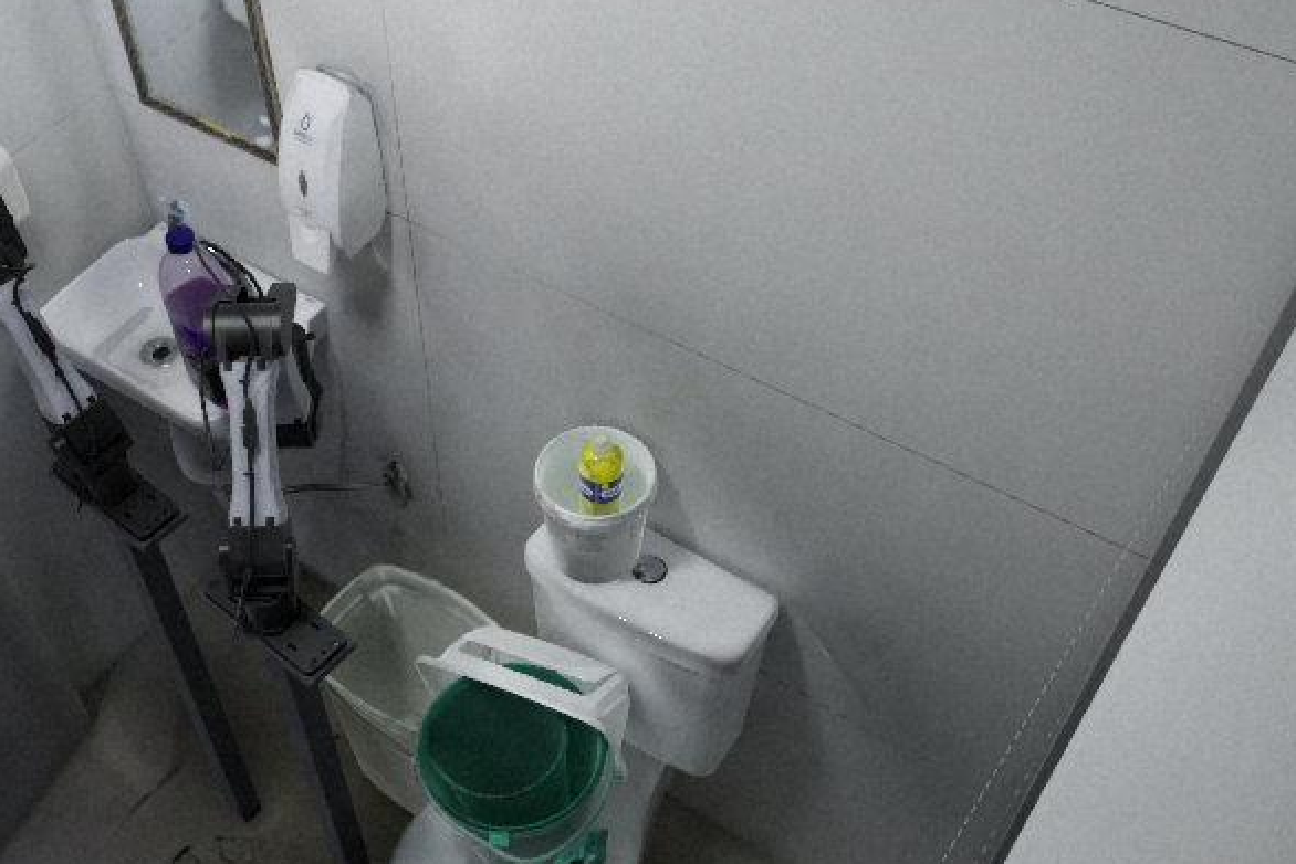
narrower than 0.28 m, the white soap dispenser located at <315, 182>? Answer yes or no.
Yes
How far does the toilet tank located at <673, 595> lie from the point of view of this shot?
2.00 m
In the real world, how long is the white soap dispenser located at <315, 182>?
0.22 m
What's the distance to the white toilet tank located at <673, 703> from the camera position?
2.08 m
